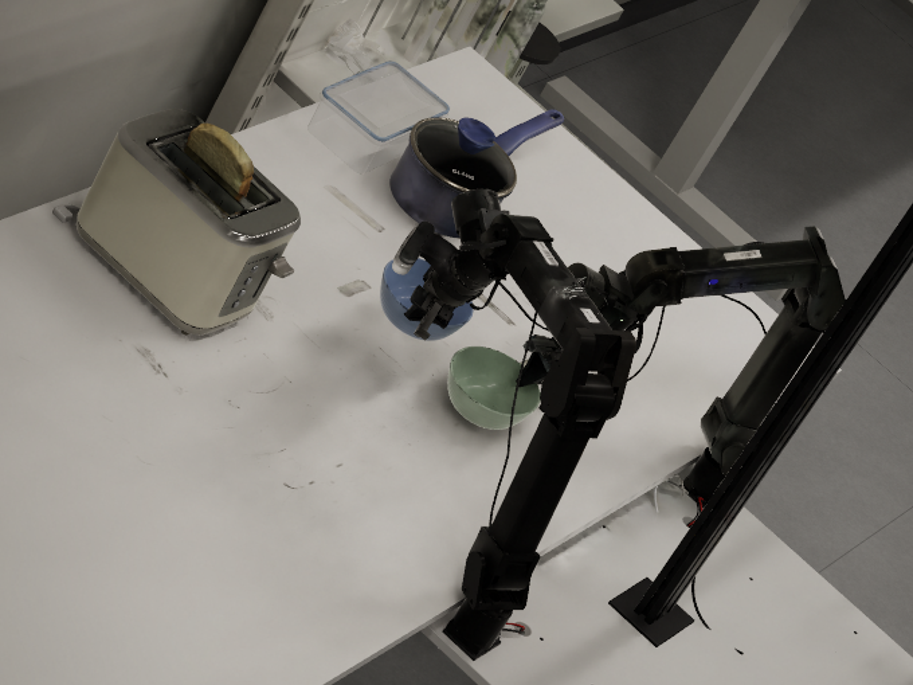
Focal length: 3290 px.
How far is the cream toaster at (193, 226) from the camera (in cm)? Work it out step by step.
True size ~ 27.2 cm
Endpoints: (109, 149), (262, 290)
Size in the image = sqrt((262 - 109)**2 + (290 - 149)**2) = 208 px
Depth = focal length * true size / size in the image = 3290 * 27.2 / 208 = 430.2 cm
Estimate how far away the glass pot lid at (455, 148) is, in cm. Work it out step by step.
True size ~ 16.9 cm
Endpoints: (413, 127), (516, 179)
Size in the image = sqrt((516 - 413)**2 + (179 - 127)**2) = 115 px
Depth = focal length * true size / size in the image = 3290 * 16.9 / 115 = 483.5 cm
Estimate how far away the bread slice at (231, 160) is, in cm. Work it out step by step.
True size ~ 10.0 cm
Endpoints: (195, 127), (251, 179)
Size in the image = sqrt((251 - 195)**2 + (179 - 127)**2) = 76 px
Depth = focal length * true size / size in the image = 3290 * 10.0 / 76 = 432.9 cm
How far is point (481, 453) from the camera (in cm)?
442.3
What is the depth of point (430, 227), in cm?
425.5
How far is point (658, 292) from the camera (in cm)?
437.2
